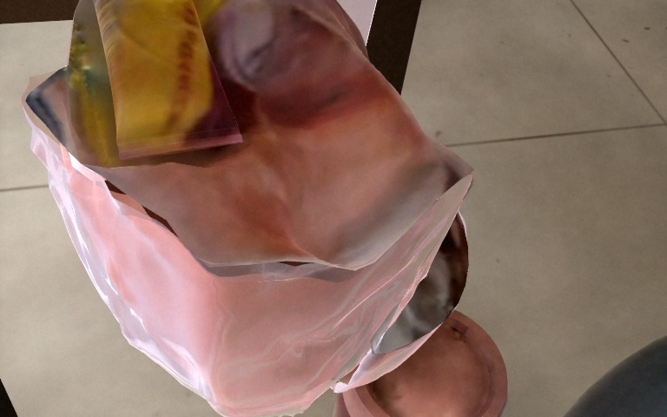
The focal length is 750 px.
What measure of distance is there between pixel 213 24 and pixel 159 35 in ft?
0.086

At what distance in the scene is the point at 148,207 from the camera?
0.194 metres

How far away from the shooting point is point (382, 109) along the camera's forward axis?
0.239 m

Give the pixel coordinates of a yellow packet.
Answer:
[157,43]

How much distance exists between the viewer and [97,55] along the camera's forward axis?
255 millimetres

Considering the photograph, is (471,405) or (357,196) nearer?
(357,196)

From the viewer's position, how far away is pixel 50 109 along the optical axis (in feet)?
0.703

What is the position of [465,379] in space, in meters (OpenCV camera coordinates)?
(0.073, 0.094, 0.418)

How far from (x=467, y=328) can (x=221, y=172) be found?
0.261 meters

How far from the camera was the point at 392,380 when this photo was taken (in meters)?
0.412

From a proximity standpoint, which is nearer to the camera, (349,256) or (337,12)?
(349,256)

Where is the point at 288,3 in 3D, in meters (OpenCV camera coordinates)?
(-0.015, -0.071, 0.260)

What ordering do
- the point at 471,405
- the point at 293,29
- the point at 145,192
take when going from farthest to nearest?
1. the point at 471,405
2. the point at 293,29
3. the point at 145,192

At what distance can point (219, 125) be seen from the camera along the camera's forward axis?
22.9cm

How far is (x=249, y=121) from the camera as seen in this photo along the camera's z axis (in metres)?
0.237

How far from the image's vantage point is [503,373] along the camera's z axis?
0.420 meters
